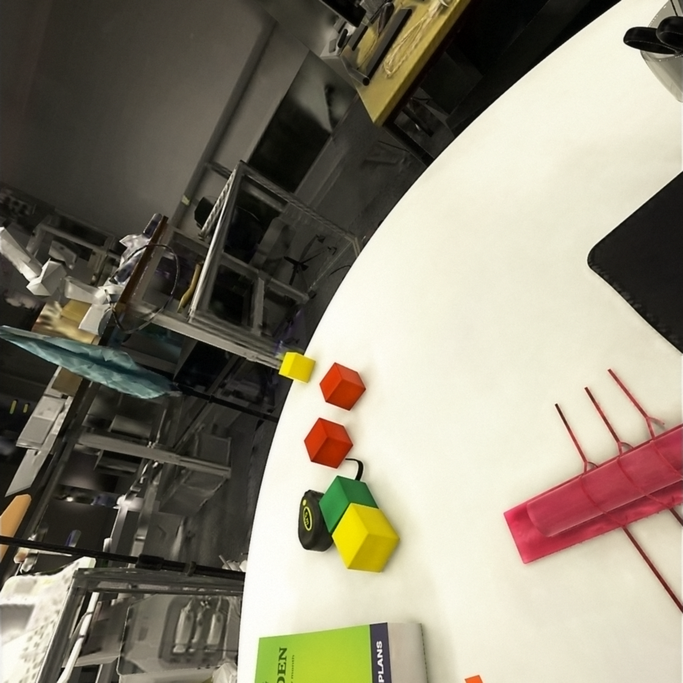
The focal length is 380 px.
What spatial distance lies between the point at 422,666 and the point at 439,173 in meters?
0.696

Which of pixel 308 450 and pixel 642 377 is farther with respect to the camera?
pixel 308 450

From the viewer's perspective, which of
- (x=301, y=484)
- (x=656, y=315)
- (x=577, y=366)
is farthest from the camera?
(x=301, y=484)

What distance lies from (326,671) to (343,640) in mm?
39

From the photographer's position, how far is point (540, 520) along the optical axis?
0.301m

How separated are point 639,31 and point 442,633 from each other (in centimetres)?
50.9

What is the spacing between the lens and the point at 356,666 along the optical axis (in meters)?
0.367

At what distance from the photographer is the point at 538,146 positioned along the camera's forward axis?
505 millimetres

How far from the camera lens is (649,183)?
0.364 metres

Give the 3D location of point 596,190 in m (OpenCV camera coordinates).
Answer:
(0.273, -0.161, 0.408)

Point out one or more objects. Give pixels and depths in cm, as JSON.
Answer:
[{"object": "green cube", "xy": [335, 511], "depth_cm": 47.6}, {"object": "yellow cube", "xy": [362, 542], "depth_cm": 41.8}, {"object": "pinkish-red tube", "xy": [539, 521], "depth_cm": 30.1}]

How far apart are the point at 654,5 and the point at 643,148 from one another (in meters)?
0.210

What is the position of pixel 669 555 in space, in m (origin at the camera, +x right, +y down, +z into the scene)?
(0.219, 0.143, 0.254)

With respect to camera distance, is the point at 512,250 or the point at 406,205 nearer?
the point at 512,250

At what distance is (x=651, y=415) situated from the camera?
0.959 ft

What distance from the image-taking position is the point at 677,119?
0.365m

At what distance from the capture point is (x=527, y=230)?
464mm

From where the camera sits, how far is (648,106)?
397 mm
